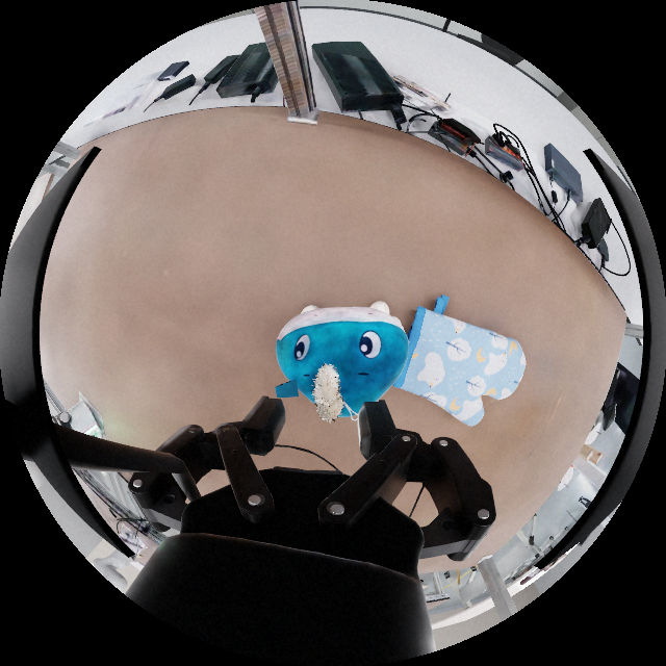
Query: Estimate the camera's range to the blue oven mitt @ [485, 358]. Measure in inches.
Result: 13.1
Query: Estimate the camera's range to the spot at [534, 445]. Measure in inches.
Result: 15.6
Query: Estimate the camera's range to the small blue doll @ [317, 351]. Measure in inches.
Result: 7.8
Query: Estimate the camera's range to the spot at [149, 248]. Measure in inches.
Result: 14.2
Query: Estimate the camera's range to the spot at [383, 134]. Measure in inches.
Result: 12.5
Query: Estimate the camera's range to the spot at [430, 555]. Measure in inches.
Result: 1.9
